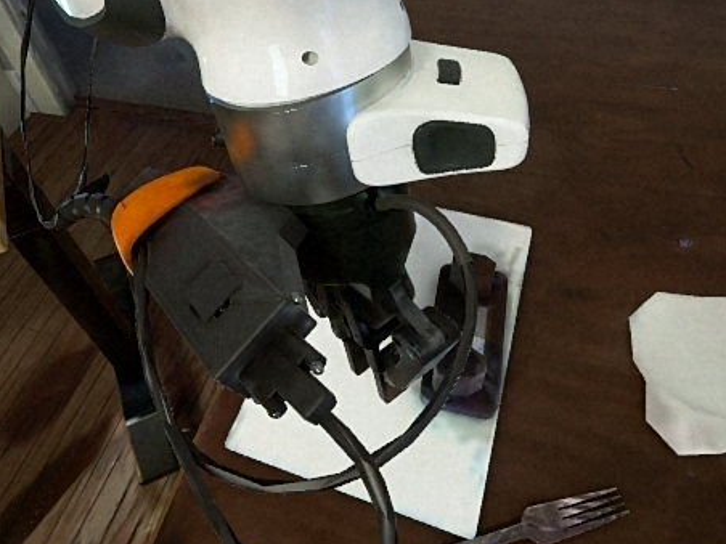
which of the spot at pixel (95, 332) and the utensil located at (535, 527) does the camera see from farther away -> the spot at pixel (95, 332)
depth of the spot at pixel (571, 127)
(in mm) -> 651 millimetres
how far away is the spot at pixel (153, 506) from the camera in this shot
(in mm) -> 1128 millimetres
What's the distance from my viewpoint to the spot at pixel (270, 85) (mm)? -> 185 millimetres
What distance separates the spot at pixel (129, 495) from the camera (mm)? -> 1141 millimetres
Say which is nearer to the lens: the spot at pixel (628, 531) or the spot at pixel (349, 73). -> the spot at pixel (349, 73)
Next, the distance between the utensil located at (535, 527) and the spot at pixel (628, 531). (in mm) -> 66 millimetres
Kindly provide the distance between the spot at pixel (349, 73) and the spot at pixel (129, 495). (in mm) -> 1211 millimetres
